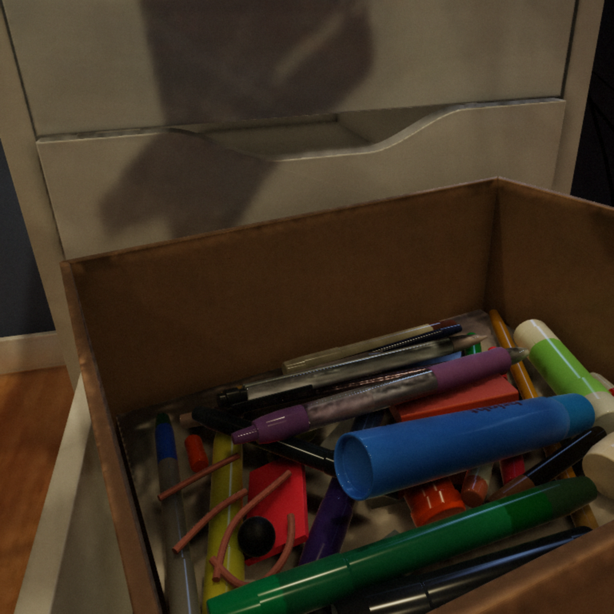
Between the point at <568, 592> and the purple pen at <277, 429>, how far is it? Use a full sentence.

Going straight from the purple pen at <277, 429> to the point at <568, 592> covers 125 mm.

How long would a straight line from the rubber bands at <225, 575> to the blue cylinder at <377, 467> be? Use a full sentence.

Between the rubber bands at <225, 575> and the blue cylinder at <377, 467>, the distance is 58 mm.

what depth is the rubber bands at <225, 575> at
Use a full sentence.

From the lens, the rubber bands at <225, 575> are about 170 mm away.

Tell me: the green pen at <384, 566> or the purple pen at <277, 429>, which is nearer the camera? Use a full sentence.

Out of the green pen at <384, 566> and the purple pen at <277, 429>, closest to the camera is the green pen.

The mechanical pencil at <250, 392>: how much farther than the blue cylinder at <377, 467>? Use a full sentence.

Subtracting the depth of the blue cylinder at <377, 467> from that of the mechanical pencil at <250, 392> gives 73 mm.

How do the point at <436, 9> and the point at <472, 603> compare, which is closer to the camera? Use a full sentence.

Of the point at <436, 9> and the point at <472, 603>, nearest the camera position is the point at <472, 603>.

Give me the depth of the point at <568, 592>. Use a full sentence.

The scene depth at the point at <568, 592> is 96 mm.

